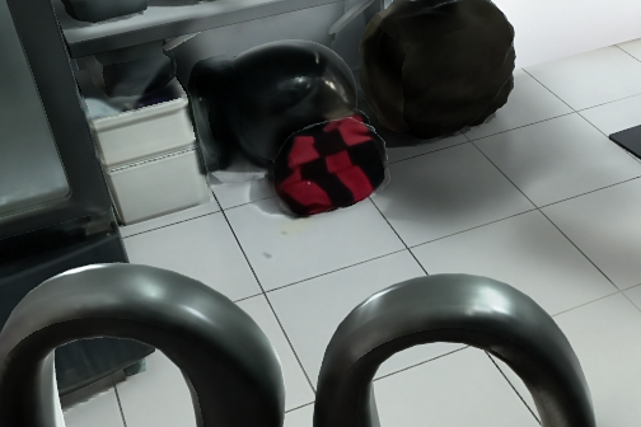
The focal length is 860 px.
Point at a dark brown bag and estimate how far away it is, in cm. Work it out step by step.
Pixel: (434, 61)
Opposite edges: (360, 78), (514, 49)
Apparent span = sqrt((514 - 360)^2 + (78 - 49)^2) = 157 px
Actual span ≈ 37.5 cm
Depth = focal length * actual span / apparent span = 860 * 37.5 / 157 = 205.4 cm
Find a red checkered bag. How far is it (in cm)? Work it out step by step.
Pixel: (342, 181)
Opposite edges: (273, 180), (385, 152)
Apparent span = sqrt((385 - 273)^2 + (180 - 152)^2) = 115 px
Actual span ≈ 24.8 cm
Depth = focal length * actual span / apparent span = 860 * 24.8 / 115 = 185.5 cm
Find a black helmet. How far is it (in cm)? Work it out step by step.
Pixel: (299, 99)
Opposite edges: (240, 119), (338, 55)
Apparent span = sqrt((338 - 240)^2 + (119 - 55)^2) = 117 px
Actual span ≈ 26.8 cm
Depth = focal length * actual span / apparent span = 860 * 26.8 / 117 = 197.0 cm
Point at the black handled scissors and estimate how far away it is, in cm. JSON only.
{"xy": [206, 318], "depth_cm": 10.6}
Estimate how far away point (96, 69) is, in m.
1.707
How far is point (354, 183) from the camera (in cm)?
184.1
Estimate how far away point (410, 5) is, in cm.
198.3
